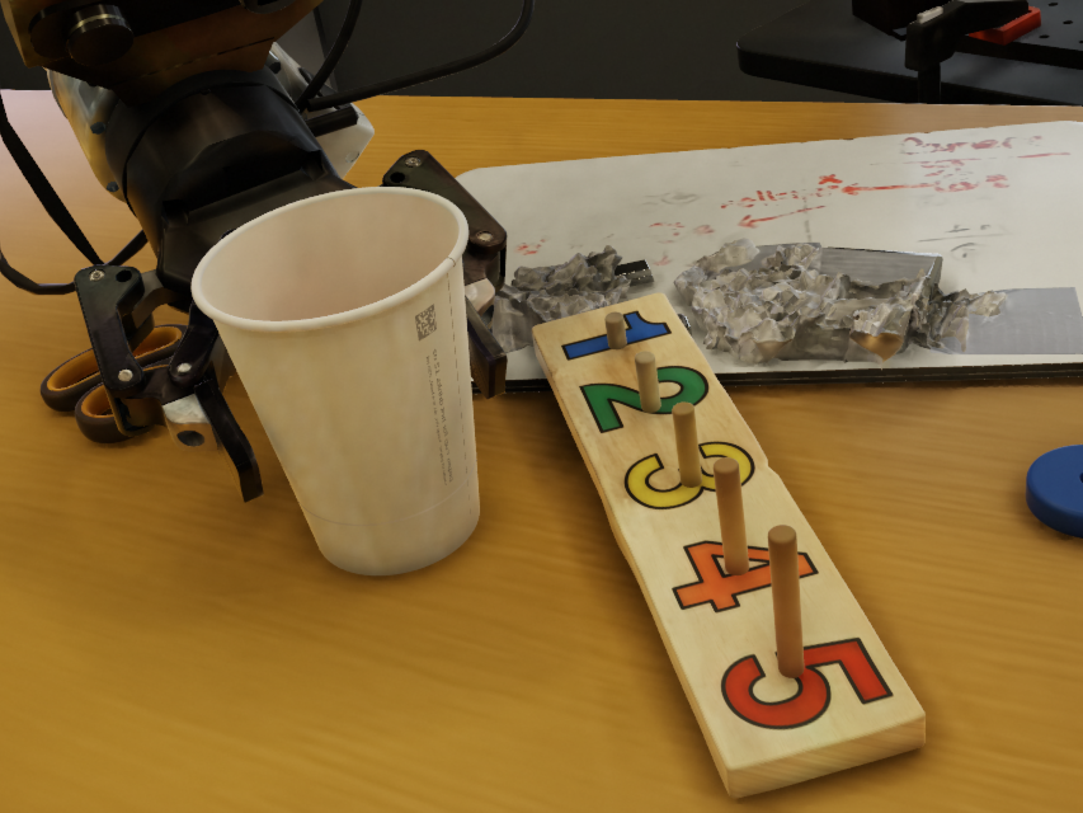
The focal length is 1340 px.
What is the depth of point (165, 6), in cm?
46.5
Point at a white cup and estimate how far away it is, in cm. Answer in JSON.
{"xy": [347, 337], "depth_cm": 38.6}
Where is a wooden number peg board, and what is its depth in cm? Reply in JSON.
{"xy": [803, 661], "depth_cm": 35.6}
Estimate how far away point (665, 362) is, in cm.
47.7
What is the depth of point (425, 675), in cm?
40.7
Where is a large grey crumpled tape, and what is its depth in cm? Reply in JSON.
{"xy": [894, 320], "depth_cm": 46.3}
